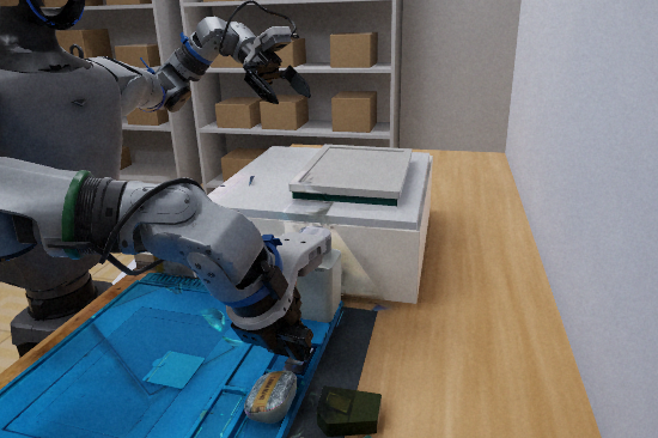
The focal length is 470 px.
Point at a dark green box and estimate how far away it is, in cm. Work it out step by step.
Location: (339, 411)
Endpoints: (315, 409), (379, 418)
Size in pixels = sqrt((379 - 315)^2 + (418 - 409)^2) = 65 px
Real size ≈ 5.8 cm
Depth = focal length * real size / size in pixels = 470 * 5.8 / 65 = 41.9 cm
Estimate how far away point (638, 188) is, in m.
0.376
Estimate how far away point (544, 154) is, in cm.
74.2
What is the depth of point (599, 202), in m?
0.466
